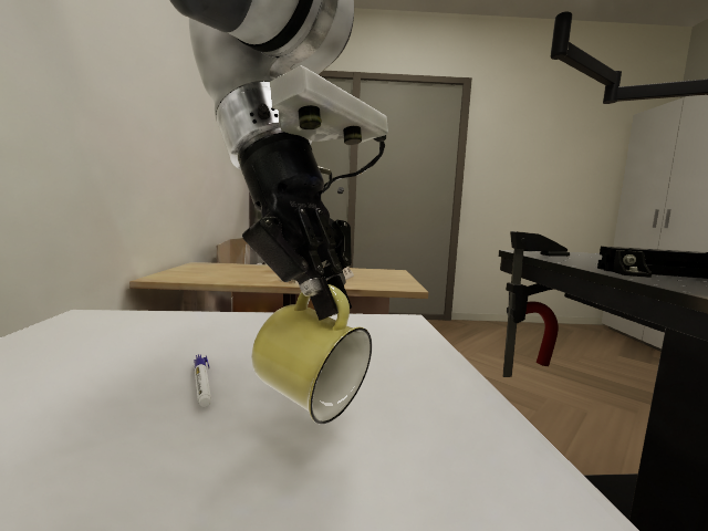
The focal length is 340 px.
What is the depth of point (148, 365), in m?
0.51
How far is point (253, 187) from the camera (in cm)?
32.6
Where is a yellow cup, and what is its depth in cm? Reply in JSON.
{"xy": [314, 358], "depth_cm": 30.0}
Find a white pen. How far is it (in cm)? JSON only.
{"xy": [205, 395], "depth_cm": 41.2}
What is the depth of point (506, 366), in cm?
60.1
